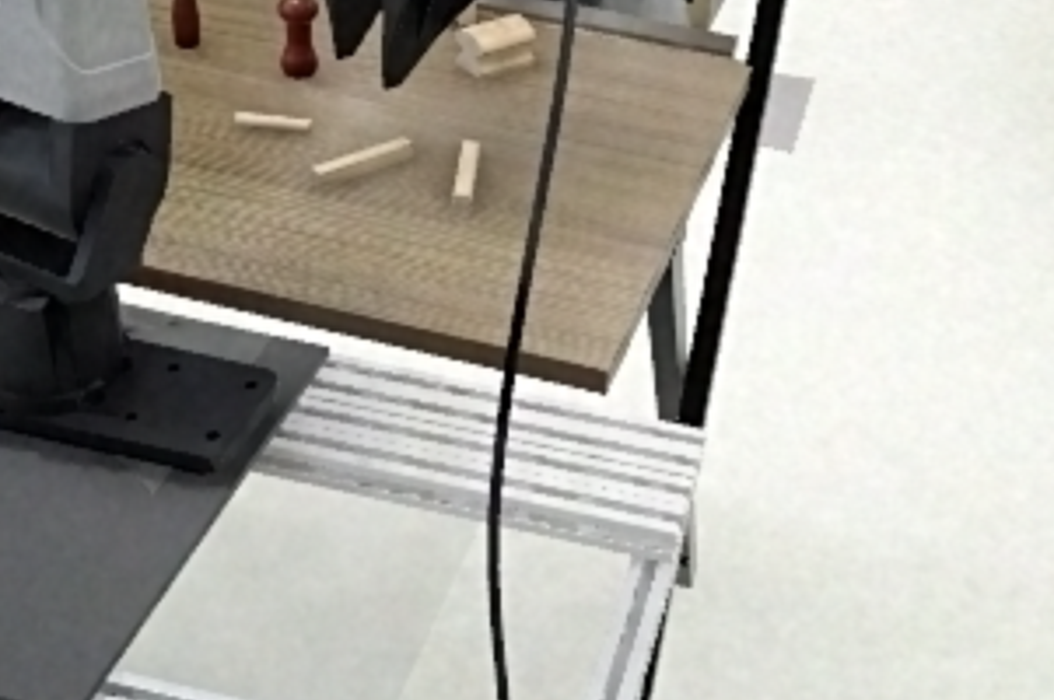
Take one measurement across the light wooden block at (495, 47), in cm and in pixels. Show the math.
Real size ≈ 5.8 cm
Edges: (455, 58), (535, 38)
Size in the image = √((535 - 455)² + (58 - 38)²) = 82 px
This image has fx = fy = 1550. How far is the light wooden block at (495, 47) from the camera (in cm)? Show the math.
Depth = focal length × real size / size in the image = 1550 × 5.8 / 82 = 109.6 cm
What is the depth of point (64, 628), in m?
0.625
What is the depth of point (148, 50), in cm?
68.6
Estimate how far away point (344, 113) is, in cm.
102.6
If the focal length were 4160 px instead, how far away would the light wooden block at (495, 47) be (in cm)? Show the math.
Depth = focal length × real size / size in the image = 4160 × 5.8 / 82 = 294.2 cm
